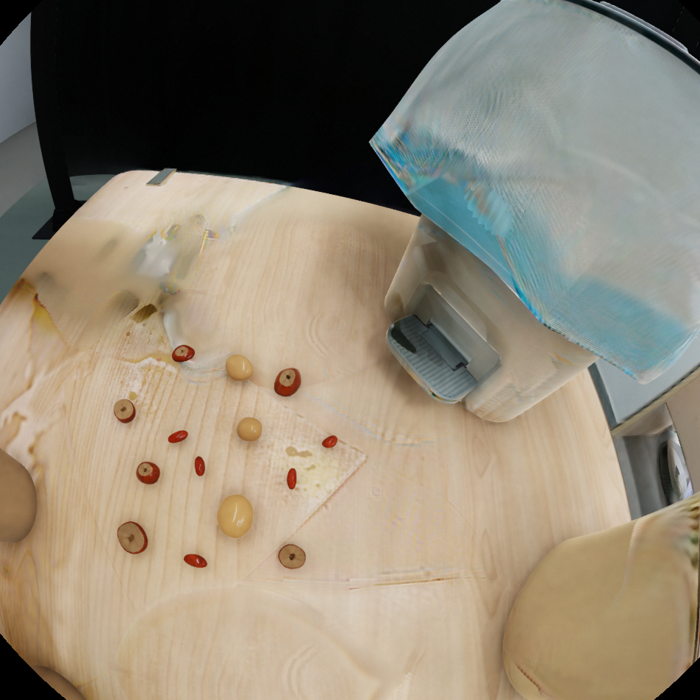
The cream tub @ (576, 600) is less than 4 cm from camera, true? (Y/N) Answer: N.
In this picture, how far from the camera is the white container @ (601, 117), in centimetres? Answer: Around 6.7 cm.
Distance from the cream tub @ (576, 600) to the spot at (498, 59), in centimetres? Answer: Around 26.4 cm.
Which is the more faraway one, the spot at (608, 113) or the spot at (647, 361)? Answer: The spot at (647, 361).
